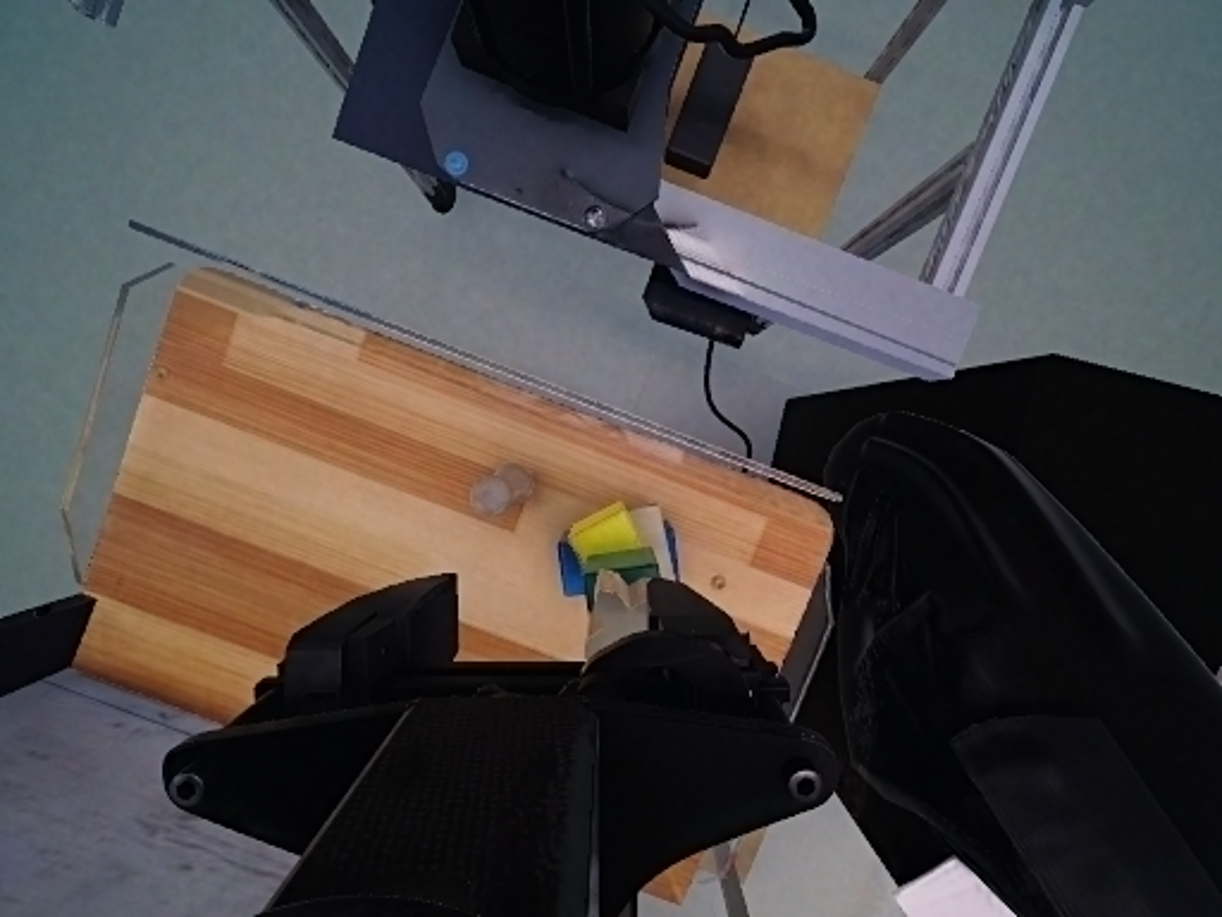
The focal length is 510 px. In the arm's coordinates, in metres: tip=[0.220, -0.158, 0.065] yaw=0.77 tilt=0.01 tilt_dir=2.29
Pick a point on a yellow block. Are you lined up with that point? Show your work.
Yellow block: at (595, 540)
Where the gripper would land: (574, 544)
Offset right in the image ≈ 0.009 m
Offset up in the image ≈ 0.001 m
Image right, in the arm's axes = (cos(yaw), sin(yaw)) = (cos(0.77), sin(0.77)) = (0.718, 0.696)
Image up, in the arm's axes = (-sin(yaw), cos(yaw)) = (-0.696, 0.718)
Move = offset right · image right + offset up · image up = 0.009 · (0.718, 0.696) + 0.001 · (-0.696, 0.718) = (0.006, 0.007) m
Goal = tip + move = (0.220, -0.158) + (0.006, 0.007) = (0.226, -0.151) m
Distance to move = √(0.006² + 0.007²) = 0.009 m
Lined up (within 0.02 m)? 0.009 < 0.02, so yes
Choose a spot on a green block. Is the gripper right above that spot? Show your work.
Green block: at (631, 562)
Where the gripper would land: (574, 544)
Offset right in the image ≈ 0.023 m
Offset up in the image ≈ -0.002 m
Image right, in the arm's axes = (cos(yaw), sin(yaw)) = (cos(0.77), sin(0.77)) = (0.718, 0.696)
Image up, in the arm's axes = (-sin(yaw), cos(yaw)) = (-0.696, 0.718)
Move = offset right · image right + offset up · image up = 0.023 · (0.718, 0.696) + (-0.002) · (-0.696, 0.718) = (0.018, 0.015) m
Goal = tip + move = (0.220, -0.158) + (0.018, 0.015) = (0.238, -0.143) m
Distance to move = √(0.018² + 0.015²) = 0.023 m
Lined up (within 0.02 m)? 0.023 ≥ 0.02, so no
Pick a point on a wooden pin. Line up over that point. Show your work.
Wooden pin: at (507, 495)
Where the gripper would land: (574, 544)
Offset right in the image ≈ -0.032 m
Offset up in the image ≈ 0.020 m
Image right, in the arm's axes = (cos(yaw), sin(yaw)) = (cos(0.77), sin(0.77)) = (0.718, 0.696)
Image up, in the arm's axes = (-sin(yaw), cos(yaw)) = (-0.696, 0.718)
Move = offset right · image right + offset up · image up = -0.032 · (0.718, 0.696) + 0.020 · (-0.696, 0.718) = (-0.037, -0.008) m
Goal = tip + move = (0.220, -0.158) + (-0.037, -0.008) = (0.183, -0.166) m
Distance to move = √((-0.037)² + (-0.008)²) = 0.038 m
Already lined up (within 0.02 m)? 0.038 ≥ 0.02, so no
